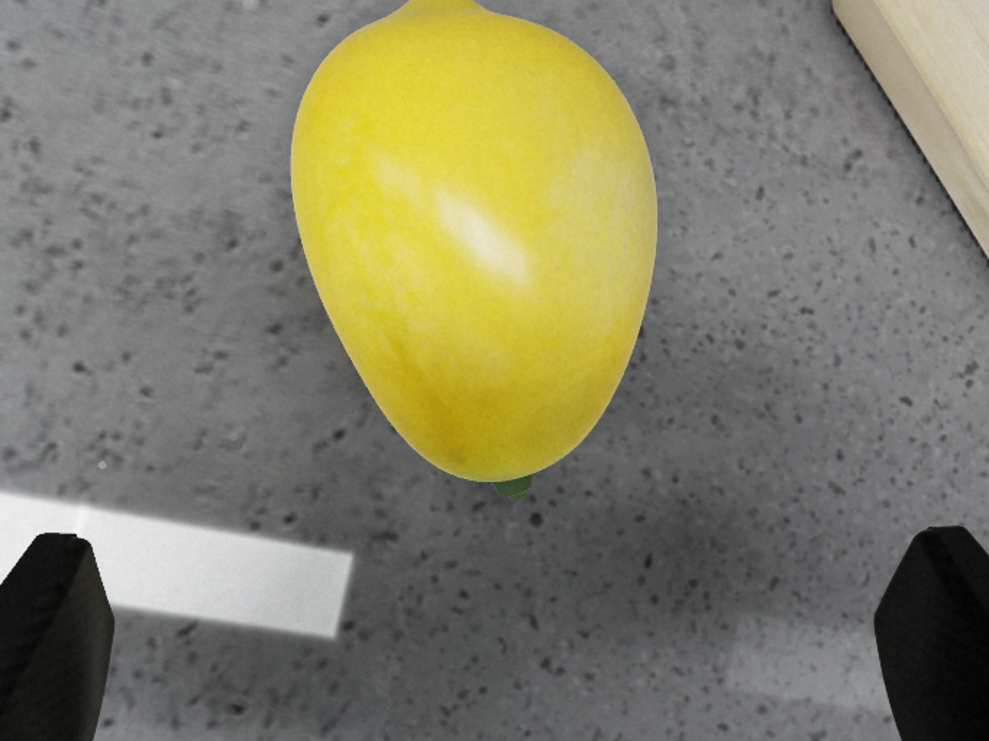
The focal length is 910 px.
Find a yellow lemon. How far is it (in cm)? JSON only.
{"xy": [523, 185], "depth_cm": 13.7}
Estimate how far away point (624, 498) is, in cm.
20.1
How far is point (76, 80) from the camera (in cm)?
18.5
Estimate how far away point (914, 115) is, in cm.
21.8
